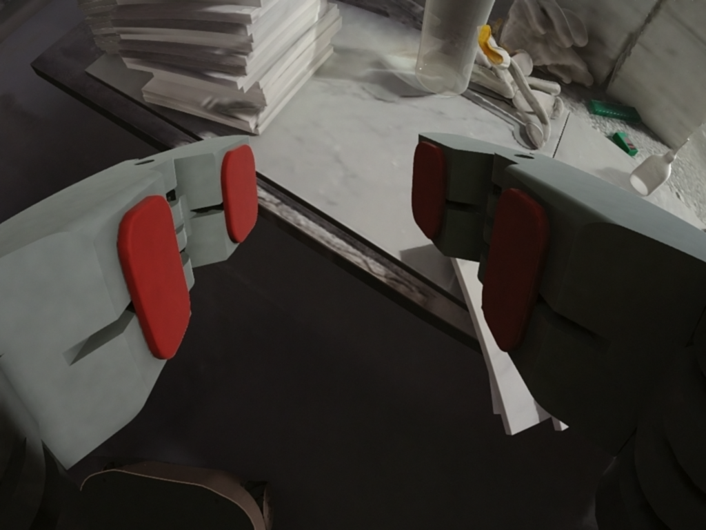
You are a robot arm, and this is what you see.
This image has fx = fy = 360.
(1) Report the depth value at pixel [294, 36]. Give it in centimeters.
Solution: 28.3 cm.
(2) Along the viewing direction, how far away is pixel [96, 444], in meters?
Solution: 0.047 m.
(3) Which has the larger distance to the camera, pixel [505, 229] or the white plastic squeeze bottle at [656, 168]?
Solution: The white plastic squeeze bottle at [656, 168].
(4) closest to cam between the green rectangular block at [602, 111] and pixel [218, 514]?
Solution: The green rectangular block at [602, 111].
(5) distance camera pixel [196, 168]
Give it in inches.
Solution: 3.7 in.
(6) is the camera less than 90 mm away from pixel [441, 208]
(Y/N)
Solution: N.
